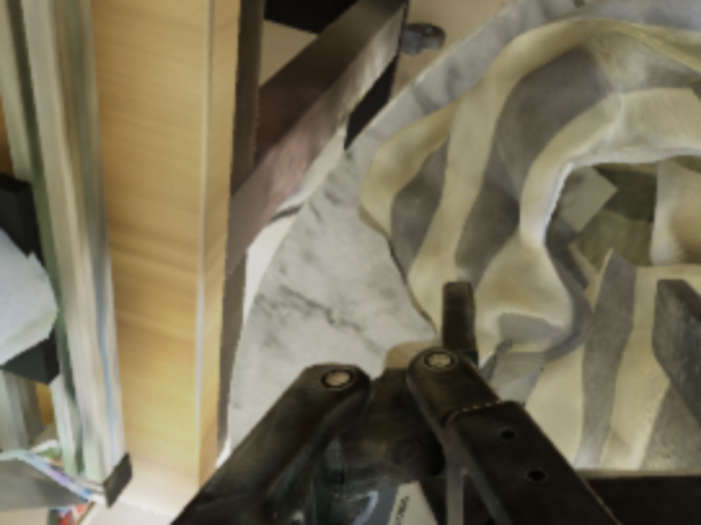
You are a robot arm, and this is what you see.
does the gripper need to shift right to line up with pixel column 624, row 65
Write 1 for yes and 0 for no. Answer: 1
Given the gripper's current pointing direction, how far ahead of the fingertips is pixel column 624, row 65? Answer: Close to 2.2 in.
